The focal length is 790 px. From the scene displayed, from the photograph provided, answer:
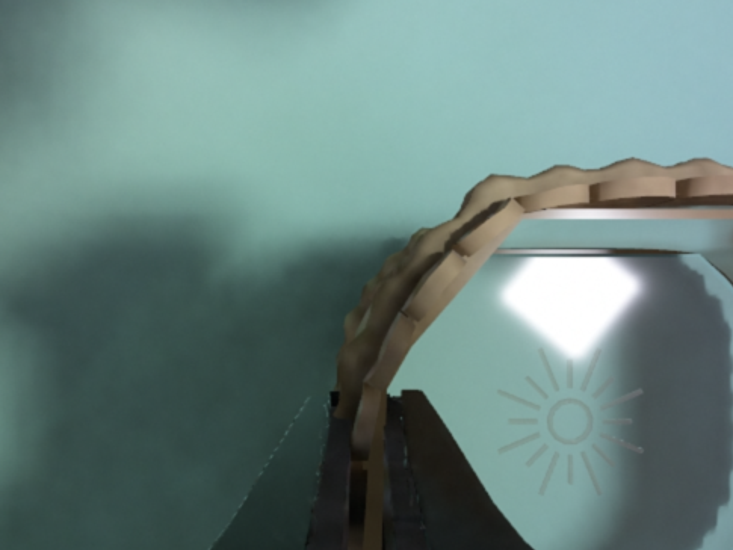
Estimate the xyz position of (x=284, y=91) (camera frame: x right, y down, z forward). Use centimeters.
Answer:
(-2.2, -4.9, 21.3)

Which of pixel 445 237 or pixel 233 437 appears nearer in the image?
pixel 445 237

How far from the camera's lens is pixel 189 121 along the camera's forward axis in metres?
0.212

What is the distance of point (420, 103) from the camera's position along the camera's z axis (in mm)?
214

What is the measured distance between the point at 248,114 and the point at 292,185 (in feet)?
0.073

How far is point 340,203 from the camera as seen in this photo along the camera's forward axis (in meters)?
0.213

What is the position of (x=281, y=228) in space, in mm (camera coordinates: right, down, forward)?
(-23, -12, 212)

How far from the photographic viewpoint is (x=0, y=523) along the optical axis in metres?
0.208

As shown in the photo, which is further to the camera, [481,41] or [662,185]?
[481,41]

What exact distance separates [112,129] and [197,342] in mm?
61

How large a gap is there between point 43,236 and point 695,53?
0.601ft

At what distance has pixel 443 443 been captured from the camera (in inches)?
3.16

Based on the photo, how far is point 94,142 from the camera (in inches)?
8.32

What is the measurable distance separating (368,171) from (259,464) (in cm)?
8.3

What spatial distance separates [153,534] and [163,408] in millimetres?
33

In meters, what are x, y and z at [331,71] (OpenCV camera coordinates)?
(-0.009, -0.055, 0.213)

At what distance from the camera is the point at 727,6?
21.6 centimetres

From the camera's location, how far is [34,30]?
0.212m

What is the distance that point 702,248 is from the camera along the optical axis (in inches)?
7.07

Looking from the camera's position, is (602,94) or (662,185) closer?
(662,185)

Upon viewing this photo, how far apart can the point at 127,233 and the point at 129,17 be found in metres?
0.058
